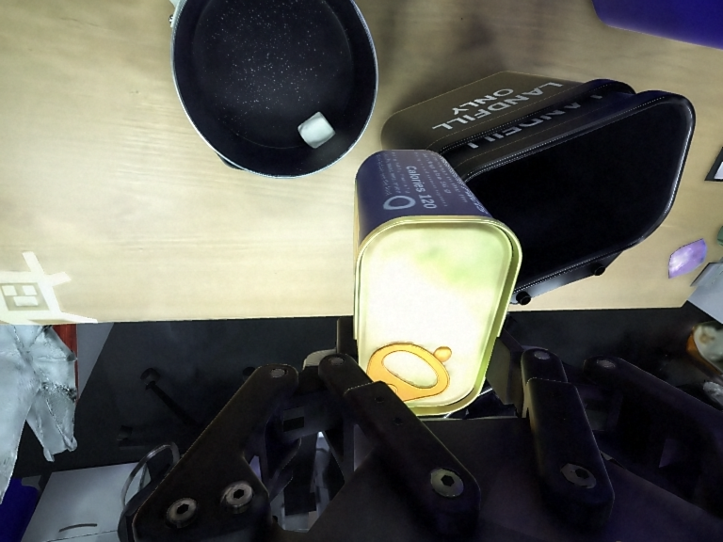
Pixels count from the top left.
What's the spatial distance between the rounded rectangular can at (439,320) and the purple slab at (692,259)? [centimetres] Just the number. 79
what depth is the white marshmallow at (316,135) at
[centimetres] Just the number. 38
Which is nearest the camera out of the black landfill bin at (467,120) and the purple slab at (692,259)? black landfill bin
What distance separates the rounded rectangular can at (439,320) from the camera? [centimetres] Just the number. 14
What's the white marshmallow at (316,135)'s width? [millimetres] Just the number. 30
